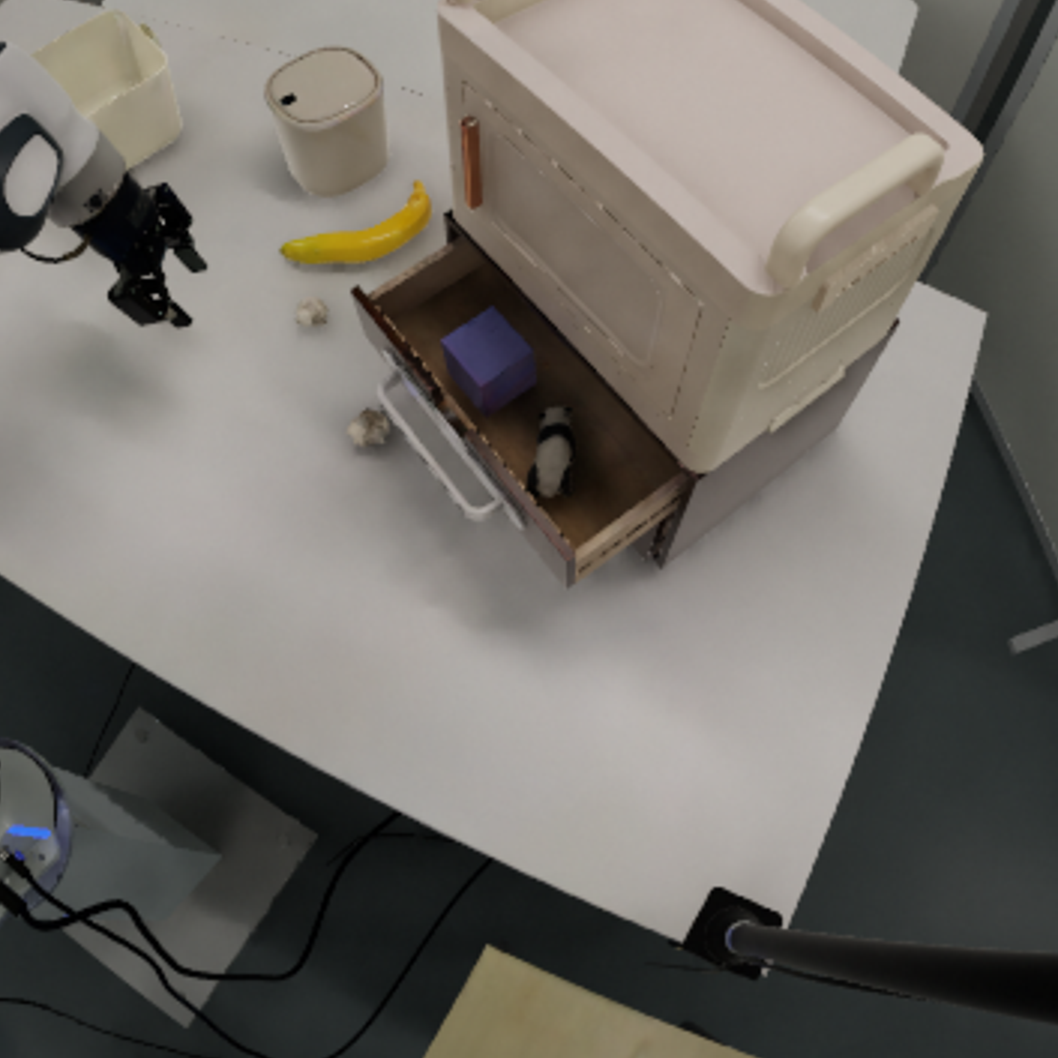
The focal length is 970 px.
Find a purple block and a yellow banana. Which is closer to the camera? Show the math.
Purple block: at (484, 373), depth ≈ 83.4 cm
Yellow banana: at (379, 238), depth ≈ 108.8 cm
Comparison: 83.4 < 108.8
Closer to the camera: purple block
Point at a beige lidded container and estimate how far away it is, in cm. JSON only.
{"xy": [337, 139], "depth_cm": 106.4}
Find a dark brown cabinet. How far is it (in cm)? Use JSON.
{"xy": [454, 286], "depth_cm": 94.4}
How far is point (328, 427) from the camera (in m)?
1.019
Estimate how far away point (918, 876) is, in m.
1.497
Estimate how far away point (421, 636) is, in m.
0.921
